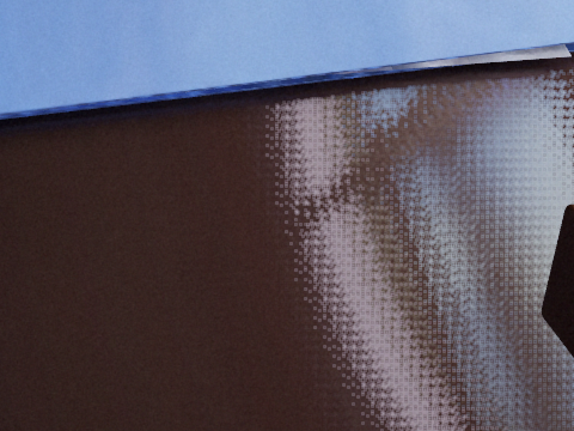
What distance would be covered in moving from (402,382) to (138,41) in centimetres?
11.3

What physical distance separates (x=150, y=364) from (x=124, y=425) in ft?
0.049

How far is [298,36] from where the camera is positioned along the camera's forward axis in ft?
0.682

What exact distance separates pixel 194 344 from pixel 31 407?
0.129ft

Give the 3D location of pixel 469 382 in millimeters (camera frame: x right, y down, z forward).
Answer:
(48, 45, 184)

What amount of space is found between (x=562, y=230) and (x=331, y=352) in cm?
9.4

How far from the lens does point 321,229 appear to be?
0.187m

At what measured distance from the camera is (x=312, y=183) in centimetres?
19.3

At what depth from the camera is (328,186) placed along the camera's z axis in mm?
195

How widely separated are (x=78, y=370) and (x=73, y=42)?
85 mm

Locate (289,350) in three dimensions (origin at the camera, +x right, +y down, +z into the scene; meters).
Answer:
(0.001, 0.033, 0.165)

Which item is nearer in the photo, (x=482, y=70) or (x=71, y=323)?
(x=71, y=323)

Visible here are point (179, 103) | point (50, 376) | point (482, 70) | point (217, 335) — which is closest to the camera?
point (50, 376)

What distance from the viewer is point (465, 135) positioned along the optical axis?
229 millimetres

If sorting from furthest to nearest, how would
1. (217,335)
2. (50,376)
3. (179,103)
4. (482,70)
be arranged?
(482,70)
(179,103)
(217,335)
(50,376)

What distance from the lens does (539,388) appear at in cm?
19.3

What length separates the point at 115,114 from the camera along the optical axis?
176 mm

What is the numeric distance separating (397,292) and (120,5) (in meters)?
0.108

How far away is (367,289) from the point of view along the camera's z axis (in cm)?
18.4

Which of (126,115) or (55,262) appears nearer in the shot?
(55,262)

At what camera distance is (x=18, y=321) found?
141 millimetres

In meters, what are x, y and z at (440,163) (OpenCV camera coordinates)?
(0.047, -0.016, 0.218)
